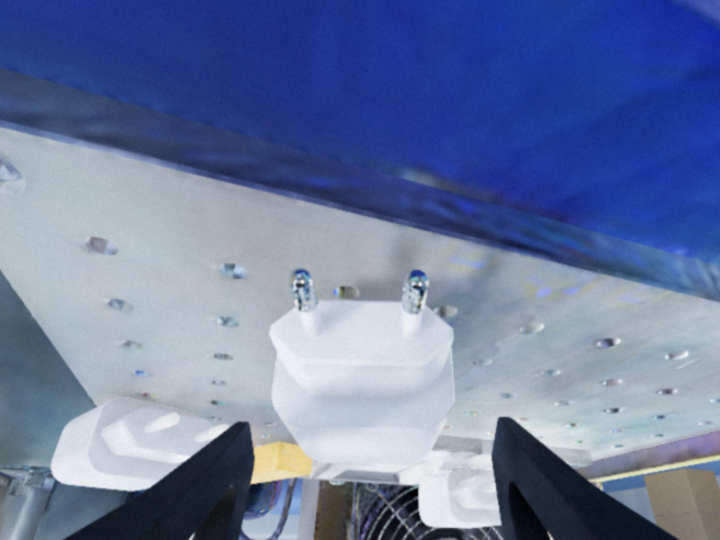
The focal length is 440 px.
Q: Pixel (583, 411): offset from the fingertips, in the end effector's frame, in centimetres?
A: 8.3 to the right; 3.9 down; 5.5 forward
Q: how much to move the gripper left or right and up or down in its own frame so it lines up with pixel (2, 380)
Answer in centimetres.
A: 15.5 to the left; 3.1 down
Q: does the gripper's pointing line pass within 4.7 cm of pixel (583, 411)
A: no
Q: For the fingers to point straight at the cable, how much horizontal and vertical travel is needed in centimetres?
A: 7.6 to the left; 22.4 down
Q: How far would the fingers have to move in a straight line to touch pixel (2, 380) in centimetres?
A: 17.0
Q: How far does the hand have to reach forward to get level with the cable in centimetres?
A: 15.9
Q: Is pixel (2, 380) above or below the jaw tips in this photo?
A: above
